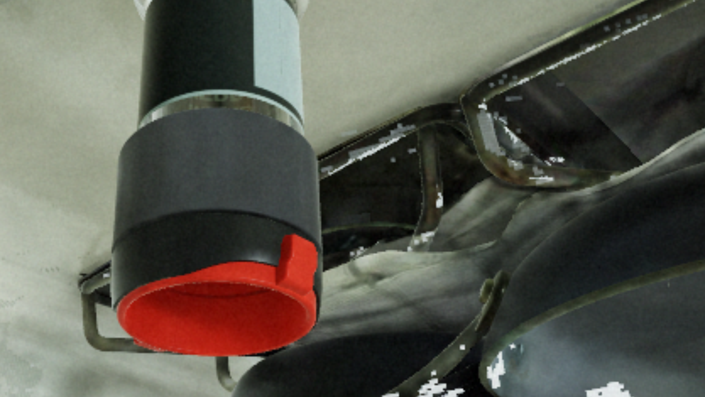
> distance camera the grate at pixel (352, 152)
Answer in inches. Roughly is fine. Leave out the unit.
12
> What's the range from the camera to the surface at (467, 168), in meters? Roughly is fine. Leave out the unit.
0.38
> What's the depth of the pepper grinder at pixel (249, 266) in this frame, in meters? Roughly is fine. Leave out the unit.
0.14
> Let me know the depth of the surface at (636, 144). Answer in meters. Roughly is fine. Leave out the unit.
0.38
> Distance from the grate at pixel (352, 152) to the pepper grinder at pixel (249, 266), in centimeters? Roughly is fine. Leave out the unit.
18
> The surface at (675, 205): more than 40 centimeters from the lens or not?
No
